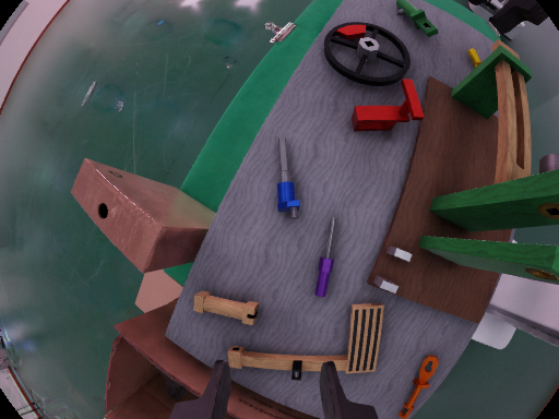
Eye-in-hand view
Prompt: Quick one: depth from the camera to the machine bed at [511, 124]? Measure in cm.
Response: Close to 10.9 cm.

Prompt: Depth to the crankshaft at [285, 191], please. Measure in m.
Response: 0.225 m.

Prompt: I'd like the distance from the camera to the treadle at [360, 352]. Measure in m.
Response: Around 0.201 m.

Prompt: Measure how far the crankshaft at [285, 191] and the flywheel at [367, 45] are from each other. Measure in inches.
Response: About 8.7 in apart.

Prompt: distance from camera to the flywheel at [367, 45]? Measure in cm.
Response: Approximately 22.6 cm.

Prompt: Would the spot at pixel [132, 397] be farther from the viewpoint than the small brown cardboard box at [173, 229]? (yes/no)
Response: Yes

